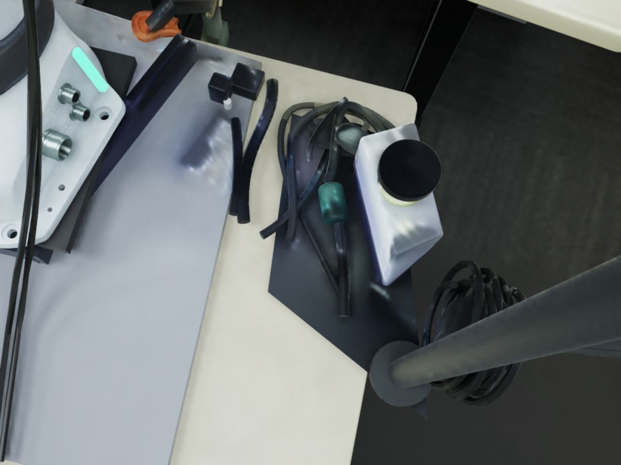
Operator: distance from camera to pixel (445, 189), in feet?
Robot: Around 5.0ft.
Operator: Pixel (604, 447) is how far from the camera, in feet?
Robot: 4.5ft or so.
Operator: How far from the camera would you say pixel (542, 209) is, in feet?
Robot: Estimated at 5.0ft.
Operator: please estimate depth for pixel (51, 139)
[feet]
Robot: It's about 1.7ft away.
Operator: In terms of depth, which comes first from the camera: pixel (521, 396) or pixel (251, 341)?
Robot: I'd say pixel (251, 341).
